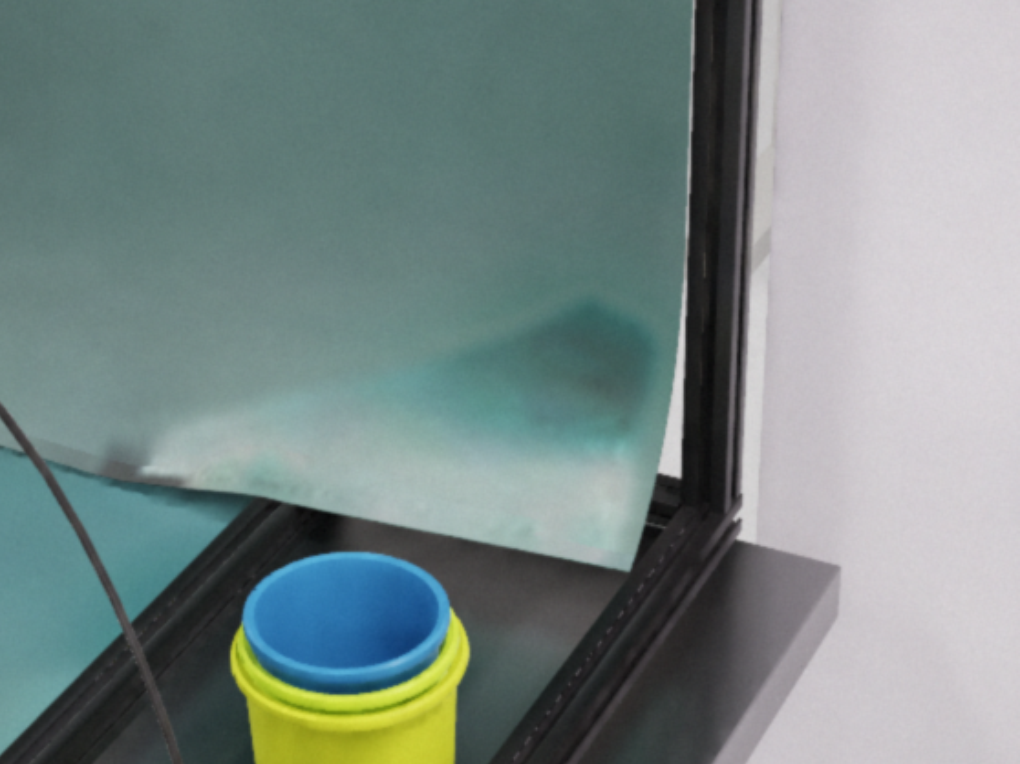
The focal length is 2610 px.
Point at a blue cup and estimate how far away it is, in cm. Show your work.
Position in the image: (335, 651)
Endpoints: (243, 623), (449, 623)
Size in pixels = 449 - 243 = 206 px
Real size ~ 7.2 cm
Distance from the camera = focal length * real size / size in pixels = 2610 * 7.2 / 206 = 91.2 cm
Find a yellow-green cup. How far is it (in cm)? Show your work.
Position in the image: (390, 753)
Endpoints: (254, 746), (454, 734)
Size in pixels = sqrt((454 - 254)**2 + (746 - 734)**2) = 200 px
Real size ~ 7.2 cm
Distance from the camera = focal length * real size / size in pixels = 2610 * 7.2 / 200 = 94.0 cm
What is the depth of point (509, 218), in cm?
104.1
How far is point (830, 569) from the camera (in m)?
1.072
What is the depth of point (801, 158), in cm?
104.2
